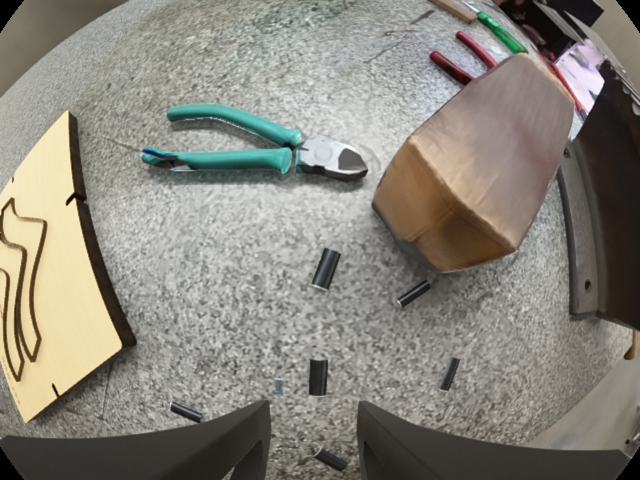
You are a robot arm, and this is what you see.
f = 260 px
| depth to the light wooden board at 45,223 (centimeters) | 13.8 |
| the teal handled pliers at 351,165 camera distance (centimeters) | 15.8 |
| real distance the spot at pixel 316,144 to the teal handled pliers at 351,165 (centimeters) | 2.6 |
| depth of the spot at pixel 316,144 (centimeters) | 16.0 |
| the brown wooden block at 485,139 distance to camera (centimeters) | 9.5 |
